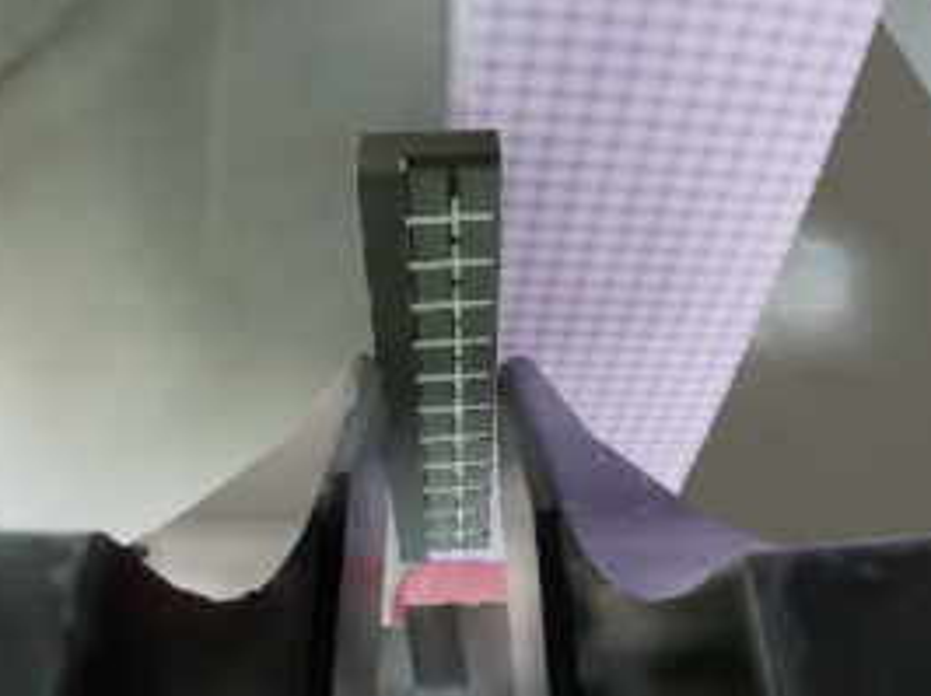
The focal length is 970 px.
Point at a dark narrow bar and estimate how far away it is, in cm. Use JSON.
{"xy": [400, 187], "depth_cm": 11.1}
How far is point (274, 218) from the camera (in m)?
0.132
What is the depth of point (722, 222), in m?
0.132
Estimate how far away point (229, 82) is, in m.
0.115
